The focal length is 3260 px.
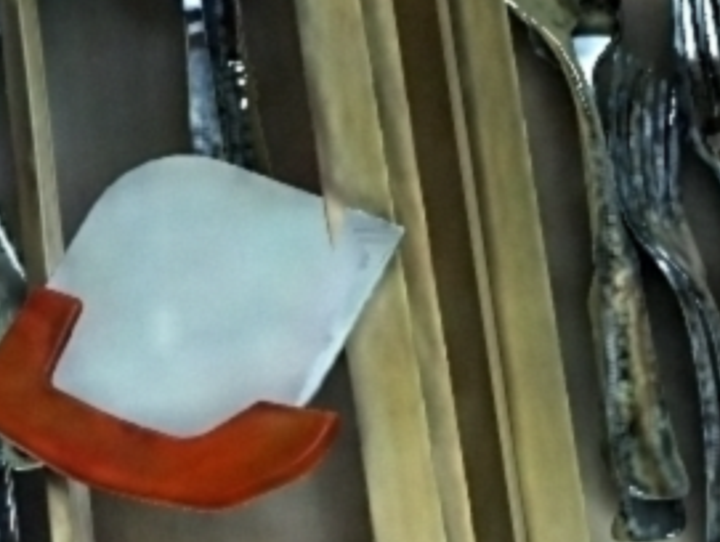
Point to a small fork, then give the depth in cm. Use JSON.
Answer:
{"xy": [684, 240], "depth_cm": 73.3}

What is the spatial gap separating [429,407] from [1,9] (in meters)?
0.138

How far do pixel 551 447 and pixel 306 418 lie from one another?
0.050 metres

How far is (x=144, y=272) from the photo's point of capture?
0.679 metres

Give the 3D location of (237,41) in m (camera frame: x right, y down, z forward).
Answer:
(-0.027, -0.051, 0.728)

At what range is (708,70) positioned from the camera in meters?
0.750

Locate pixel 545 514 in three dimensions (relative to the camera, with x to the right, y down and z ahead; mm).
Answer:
(37, 48, 650)

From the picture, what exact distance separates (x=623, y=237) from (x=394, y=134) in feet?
0.210

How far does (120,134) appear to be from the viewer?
29.50 inches

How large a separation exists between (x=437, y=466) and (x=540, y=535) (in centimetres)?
2.6

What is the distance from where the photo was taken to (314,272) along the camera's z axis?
67.1 centimetres

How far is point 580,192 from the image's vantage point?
744mm

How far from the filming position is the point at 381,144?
0.683m

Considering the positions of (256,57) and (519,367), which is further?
(256,57)

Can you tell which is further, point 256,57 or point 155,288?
point 256,57

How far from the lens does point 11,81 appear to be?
0.710m

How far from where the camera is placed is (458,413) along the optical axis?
2.364 feet
